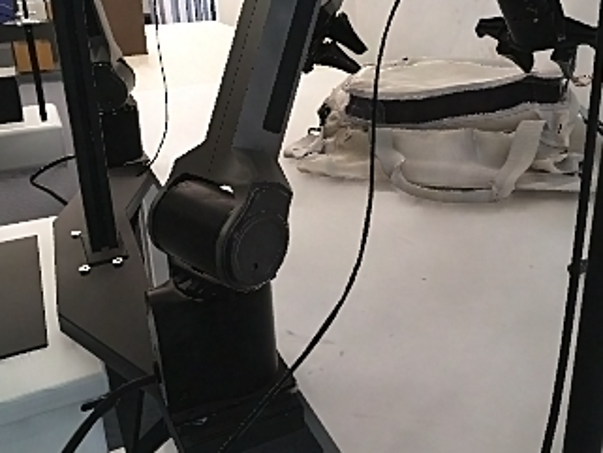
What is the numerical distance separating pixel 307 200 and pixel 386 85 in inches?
9.90

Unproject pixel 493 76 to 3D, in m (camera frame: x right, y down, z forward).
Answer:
(0.314, -0.247, 0.957)

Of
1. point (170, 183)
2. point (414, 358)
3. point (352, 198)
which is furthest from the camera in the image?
point (352, 198)

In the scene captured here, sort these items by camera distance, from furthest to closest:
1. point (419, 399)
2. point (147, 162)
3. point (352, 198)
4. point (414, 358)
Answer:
point (147, 162)
point (352, 198)
point (414, 358)
point (419, 399)

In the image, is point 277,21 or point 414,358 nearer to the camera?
point 277,21

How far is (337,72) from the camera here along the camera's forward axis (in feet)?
5.652

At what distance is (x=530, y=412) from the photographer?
47.5 centimetres

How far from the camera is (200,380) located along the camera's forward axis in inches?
17.86

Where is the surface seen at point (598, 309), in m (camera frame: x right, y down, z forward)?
(0.125, 0.034, 0.256)

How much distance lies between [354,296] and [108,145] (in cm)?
51.7

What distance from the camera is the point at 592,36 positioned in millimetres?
693

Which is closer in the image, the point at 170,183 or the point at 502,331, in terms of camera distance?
the point at 170,183

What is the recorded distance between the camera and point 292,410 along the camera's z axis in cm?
47.8

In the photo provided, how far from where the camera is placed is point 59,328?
2.084ft

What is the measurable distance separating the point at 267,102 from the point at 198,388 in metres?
0.211

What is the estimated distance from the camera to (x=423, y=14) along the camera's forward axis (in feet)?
4.912

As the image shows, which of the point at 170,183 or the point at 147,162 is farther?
the point at 147,162

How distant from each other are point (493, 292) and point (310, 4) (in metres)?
0.360

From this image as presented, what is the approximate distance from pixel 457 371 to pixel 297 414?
0.464 feet

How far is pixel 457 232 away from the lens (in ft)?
2.481

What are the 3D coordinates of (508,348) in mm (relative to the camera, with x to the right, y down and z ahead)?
(184, 106, 546)

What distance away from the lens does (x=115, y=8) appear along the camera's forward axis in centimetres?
202.3

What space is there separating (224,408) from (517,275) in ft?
1.178
